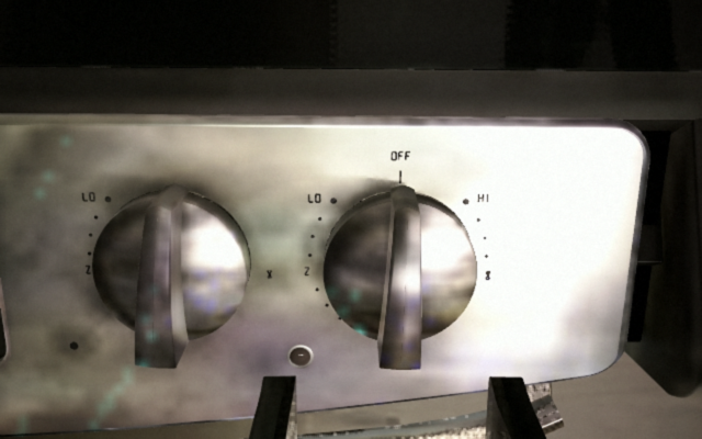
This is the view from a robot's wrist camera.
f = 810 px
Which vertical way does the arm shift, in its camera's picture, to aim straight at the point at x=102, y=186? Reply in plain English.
Shift up, then it points at the point at x=102, y=186.
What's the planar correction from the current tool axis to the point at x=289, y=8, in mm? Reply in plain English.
The in-plane displacement from the gripper axis to the point at x=289, y=8 amounts to 30 mm left and 80 mm up.
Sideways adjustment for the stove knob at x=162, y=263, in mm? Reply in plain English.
Should be 66 mm left.
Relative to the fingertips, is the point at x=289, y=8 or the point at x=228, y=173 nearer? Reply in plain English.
the point at x=228, y=173
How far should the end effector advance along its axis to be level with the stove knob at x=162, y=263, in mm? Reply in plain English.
Approximately 61 mm.
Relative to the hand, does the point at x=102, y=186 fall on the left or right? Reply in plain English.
From what I can see, left.
